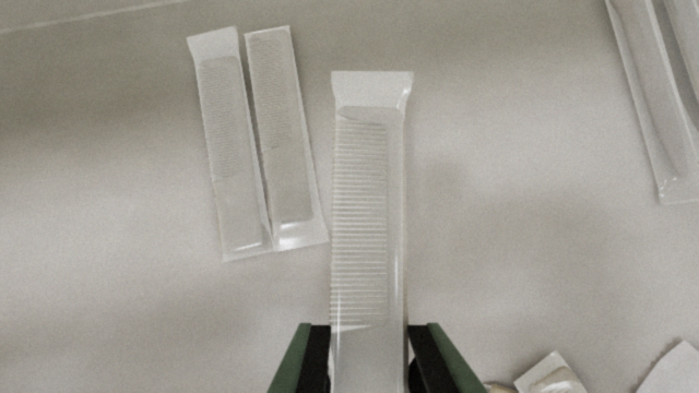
Nearer to camera: the clear wrapped toothbrush @ (671, 129), or the wrapped cream comb @ (382, 289)? Answer: wrapped cream comb
What is the distance between the clear wrapped toothbrush @ (671, 129) and the wrapped cream comb @ (382, 289), measured point to point? In millimetres, please. Just the number. Answer: 226
From where this photo was taken, how far away is the spot at pixel (21, 38)? In millimetres, please. Just the number. Answer: 208
Depth estimate for the spot at pixel (696, 335), please. In millimetres, please. Just the number. Answer: 176
Between the spot at pixel (142, 382) and the spot at pixel (78, 109), which is further from where the shot was taken? Answer: spot at pixel (78, 109)
